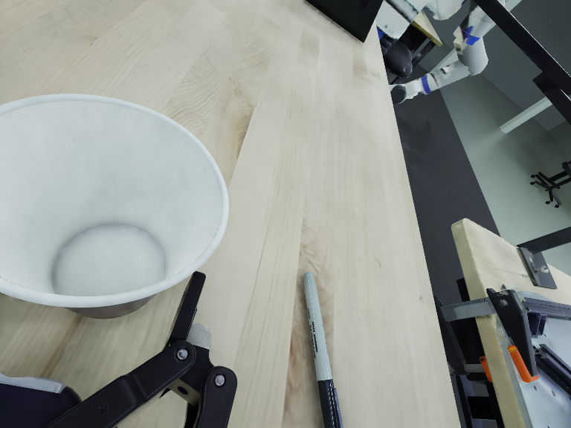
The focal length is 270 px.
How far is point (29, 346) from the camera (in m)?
0.14
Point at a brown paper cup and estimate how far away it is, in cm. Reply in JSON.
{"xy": [110, 218], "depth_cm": 17.7}
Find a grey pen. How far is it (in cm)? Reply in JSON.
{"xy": [320, 363], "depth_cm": 20.8}
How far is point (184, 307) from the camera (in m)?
0.13
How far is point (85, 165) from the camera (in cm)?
13.5
